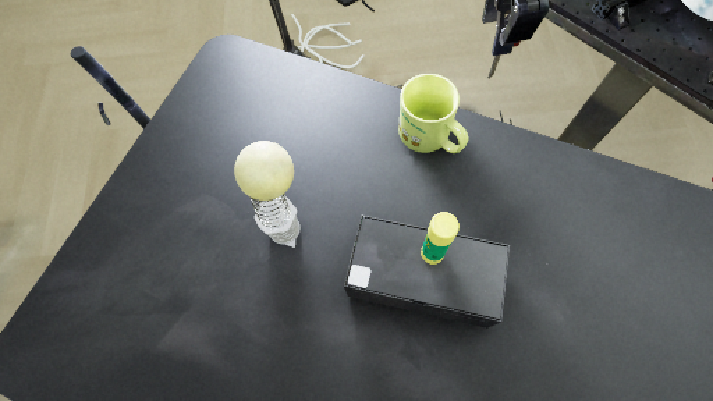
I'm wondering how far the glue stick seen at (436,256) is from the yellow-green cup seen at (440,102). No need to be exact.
11 inches.
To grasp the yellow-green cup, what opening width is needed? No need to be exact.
3 inches.
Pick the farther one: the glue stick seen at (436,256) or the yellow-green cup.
The yellow-green cup.
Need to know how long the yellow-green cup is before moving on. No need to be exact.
5 inches.
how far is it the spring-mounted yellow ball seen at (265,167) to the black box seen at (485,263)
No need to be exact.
12 inches.
